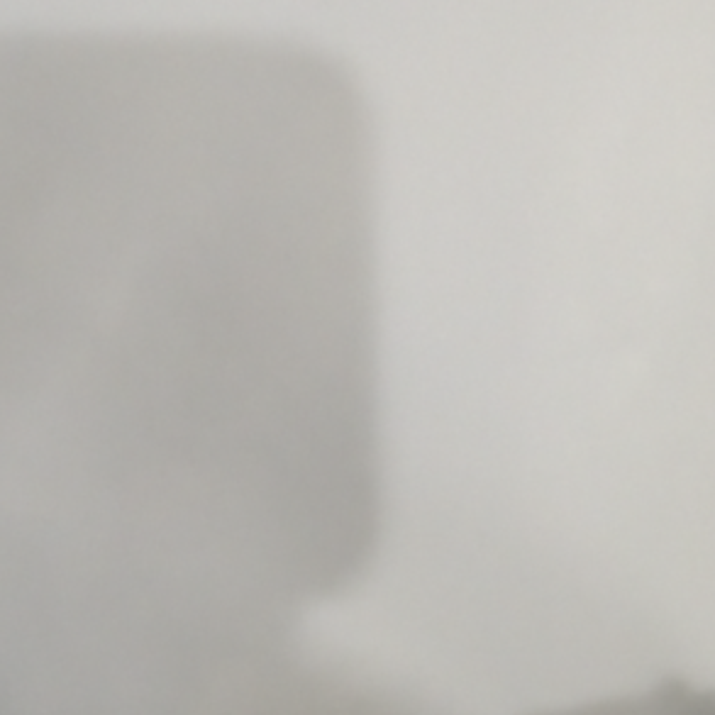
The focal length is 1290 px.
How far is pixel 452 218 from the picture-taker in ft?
0.323

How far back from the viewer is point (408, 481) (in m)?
0.099

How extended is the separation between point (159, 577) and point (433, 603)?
0.021m

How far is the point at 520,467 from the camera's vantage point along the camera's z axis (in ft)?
0.326

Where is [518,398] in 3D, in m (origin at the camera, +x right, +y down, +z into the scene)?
(0.012, 0.003, 0.099)

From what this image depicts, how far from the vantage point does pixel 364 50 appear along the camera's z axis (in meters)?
0.097

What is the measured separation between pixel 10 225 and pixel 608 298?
4.6cm

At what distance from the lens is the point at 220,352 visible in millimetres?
97

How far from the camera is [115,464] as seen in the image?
0.318 ft

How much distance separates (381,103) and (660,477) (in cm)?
3.5

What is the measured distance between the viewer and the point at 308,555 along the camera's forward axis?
0.098m

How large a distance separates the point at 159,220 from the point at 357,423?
21 mm

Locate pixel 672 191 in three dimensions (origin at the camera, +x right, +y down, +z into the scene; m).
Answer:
(0.024, -0.013, 0.098)

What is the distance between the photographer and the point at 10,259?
0.096 meters

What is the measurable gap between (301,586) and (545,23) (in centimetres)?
4.7

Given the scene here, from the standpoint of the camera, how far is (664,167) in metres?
0.099

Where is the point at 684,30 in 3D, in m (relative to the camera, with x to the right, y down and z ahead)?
(0.025, -0.025, 0.098)

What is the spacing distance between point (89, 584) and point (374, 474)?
0.023 m
